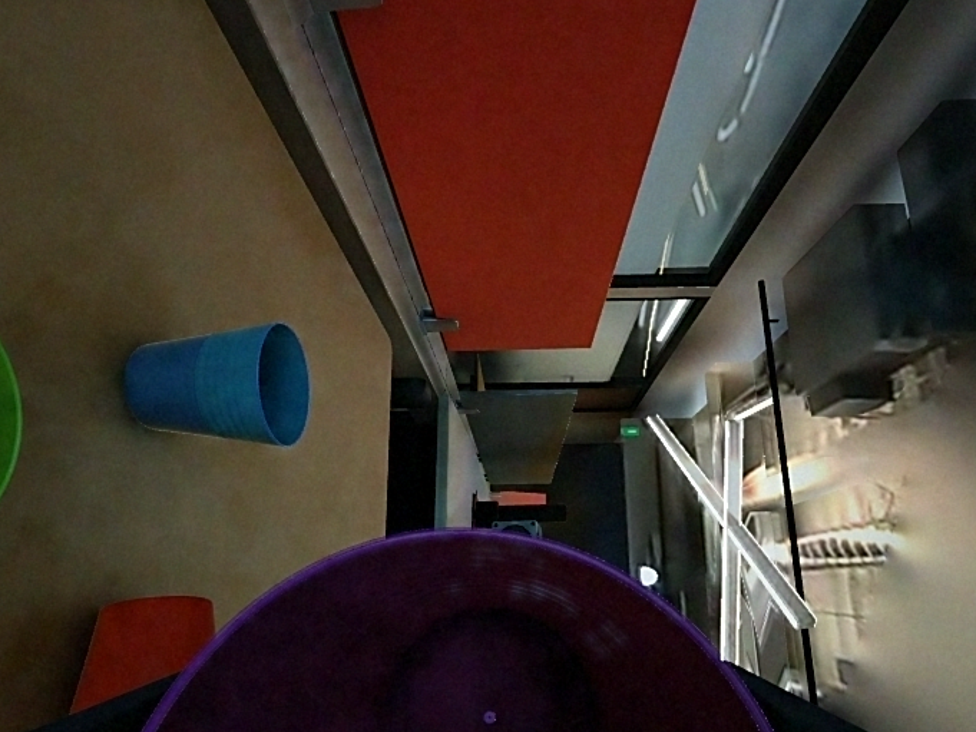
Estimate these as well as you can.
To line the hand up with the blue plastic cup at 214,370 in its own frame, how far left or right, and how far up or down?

Move the gripper 15.7cm left and 2.2cm up.

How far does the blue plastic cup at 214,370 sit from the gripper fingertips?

27.9cm, roughly.

